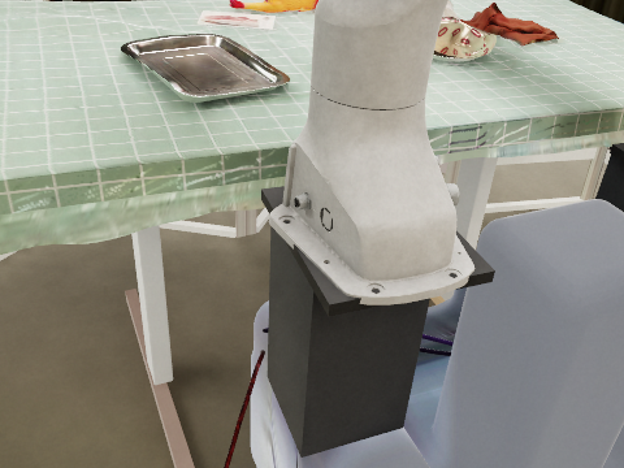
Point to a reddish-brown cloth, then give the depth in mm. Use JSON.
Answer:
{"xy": [511, 27], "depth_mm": 1281}

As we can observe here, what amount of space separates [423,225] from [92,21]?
0.850 m

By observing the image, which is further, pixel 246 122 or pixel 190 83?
pixel 190 83

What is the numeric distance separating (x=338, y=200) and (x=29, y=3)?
94.6 centimetres

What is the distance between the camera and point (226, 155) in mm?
794

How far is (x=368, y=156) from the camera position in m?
0.573

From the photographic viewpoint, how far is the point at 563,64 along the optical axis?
1.175m

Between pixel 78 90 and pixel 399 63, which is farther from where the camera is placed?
pixel 78 90

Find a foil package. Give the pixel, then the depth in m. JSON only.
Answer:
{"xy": [450, 29], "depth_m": 1.131}

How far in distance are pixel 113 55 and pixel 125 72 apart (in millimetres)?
77

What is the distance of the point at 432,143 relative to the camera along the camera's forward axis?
2.964 ft

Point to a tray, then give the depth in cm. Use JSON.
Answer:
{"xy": [209, 76], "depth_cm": 100.0}

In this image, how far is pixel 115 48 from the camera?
1.077m

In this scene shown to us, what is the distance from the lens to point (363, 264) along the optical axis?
56.7cm

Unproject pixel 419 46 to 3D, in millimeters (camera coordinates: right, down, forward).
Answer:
(92, -160, 545)

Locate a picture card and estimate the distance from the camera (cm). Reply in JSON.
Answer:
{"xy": [254, 21], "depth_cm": 125.2}

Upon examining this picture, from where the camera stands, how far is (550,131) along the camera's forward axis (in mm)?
978

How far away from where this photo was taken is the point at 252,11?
1.319 metres

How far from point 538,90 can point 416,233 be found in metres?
0.612

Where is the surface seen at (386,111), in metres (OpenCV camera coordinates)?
(0.067, -0.109, 0.568)

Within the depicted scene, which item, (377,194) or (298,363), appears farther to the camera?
(298,363)
